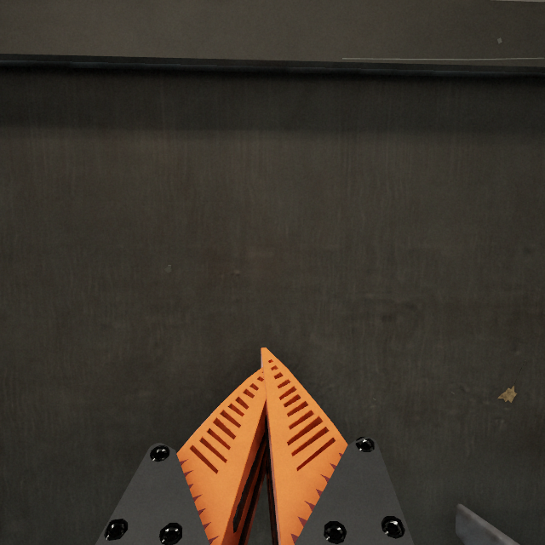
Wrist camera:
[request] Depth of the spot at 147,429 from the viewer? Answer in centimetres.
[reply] It's roughly 15.3 centimetres from the lens.
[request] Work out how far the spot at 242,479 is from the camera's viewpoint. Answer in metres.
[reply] About 0.092 metres from the camera.
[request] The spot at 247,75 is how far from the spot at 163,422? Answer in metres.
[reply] 0.118 metres or so.
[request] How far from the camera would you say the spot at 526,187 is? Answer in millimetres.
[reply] 148 millimetres or so.
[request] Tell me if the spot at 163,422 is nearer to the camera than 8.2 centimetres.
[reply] no
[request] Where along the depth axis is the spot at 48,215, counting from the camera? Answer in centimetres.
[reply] That's 13.9 centimetres.
